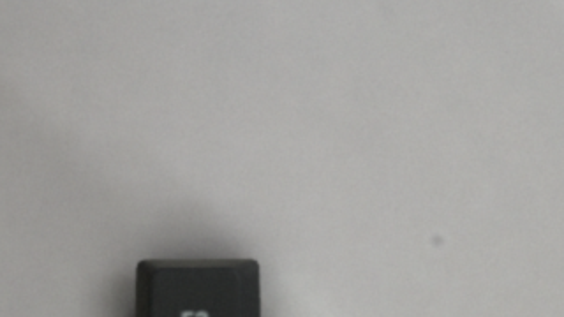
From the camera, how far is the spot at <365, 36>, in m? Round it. Around 0.11 m.
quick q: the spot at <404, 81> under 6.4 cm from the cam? No.
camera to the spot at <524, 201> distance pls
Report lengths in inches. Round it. Around 4 in.
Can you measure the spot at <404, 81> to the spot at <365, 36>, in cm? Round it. Around 1 cm.
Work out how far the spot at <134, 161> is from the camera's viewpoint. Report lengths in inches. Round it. Around 4 in.
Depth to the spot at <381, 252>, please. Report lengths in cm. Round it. Around 11 cm.
